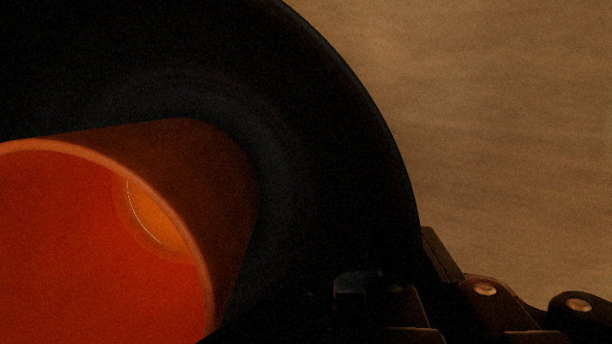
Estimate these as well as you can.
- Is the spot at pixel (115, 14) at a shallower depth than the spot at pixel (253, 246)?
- yes
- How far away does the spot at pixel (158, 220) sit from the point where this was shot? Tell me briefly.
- About 8.5 inches from the camera.
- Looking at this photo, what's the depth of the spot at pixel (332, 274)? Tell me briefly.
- 8.0 inches.
